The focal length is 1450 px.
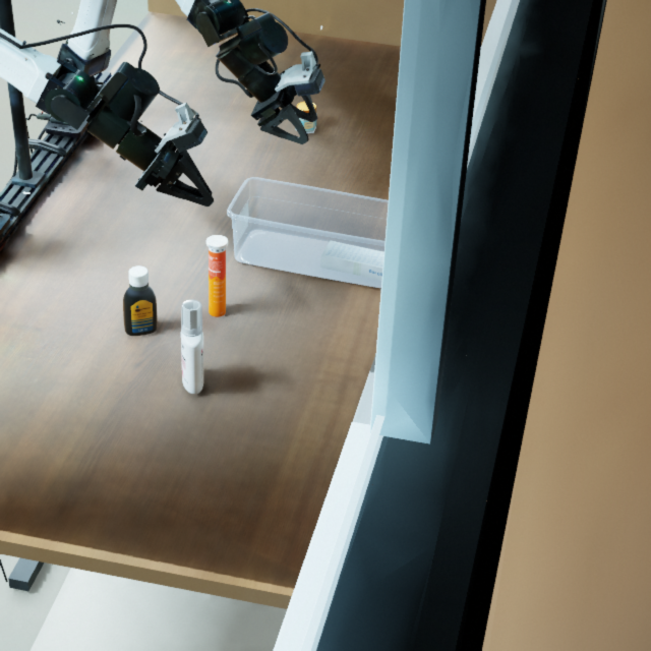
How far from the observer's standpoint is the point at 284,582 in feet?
6.132

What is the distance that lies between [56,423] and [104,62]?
878 millimetres

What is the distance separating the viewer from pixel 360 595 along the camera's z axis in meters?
1.375

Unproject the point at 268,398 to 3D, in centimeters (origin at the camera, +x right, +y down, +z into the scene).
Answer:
(-8.6, 10.9, 216.9)

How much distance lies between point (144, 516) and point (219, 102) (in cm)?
119.4

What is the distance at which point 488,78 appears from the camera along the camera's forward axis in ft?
7.186

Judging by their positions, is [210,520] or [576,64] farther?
[576,64]

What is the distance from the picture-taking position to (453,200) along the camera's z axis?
4.493ft

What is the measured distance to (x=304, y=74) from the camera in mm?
2426

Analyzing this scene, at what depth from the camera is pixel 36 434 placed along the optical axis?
208.0 centimetres

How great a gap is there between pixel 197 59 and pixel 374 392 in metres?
1.699

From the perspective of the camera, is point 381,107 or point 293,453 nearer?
point 293,453

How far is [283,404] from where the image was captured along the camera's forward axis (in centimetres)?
215.9

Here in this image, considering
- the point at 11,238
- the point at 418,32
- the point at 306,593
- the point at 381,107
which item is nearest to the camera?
the point at 418,32

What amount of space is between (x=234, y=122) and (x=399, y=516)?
5.019 feet

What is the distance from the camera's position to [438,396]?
1.540m

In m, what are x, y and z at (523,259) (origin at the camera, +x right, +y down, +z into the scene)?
(0.253, -0.084, 1.852)
